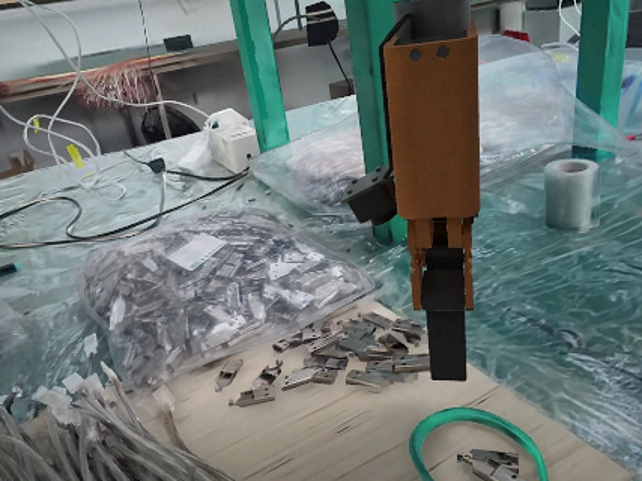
- distance from camera to the plug shell @ (x=417, y=367)?
- 35.0 cm
- Can you tell how far the green ring @ (x=421, y=427) is from the camera?
- 35.4 cm
- Compute the depth of the surface at (x=400, y=424) in camera coordinates.
- 36.9 cm
- How far off is the surface at (x=420, y=442) from whoever took this picture?
- 34.3 cm
- Depth-wise, which is further back, the surface at (x=414, y=466) or the surface at (x=412, y=326)?
- The surface at (x=412, y=326)
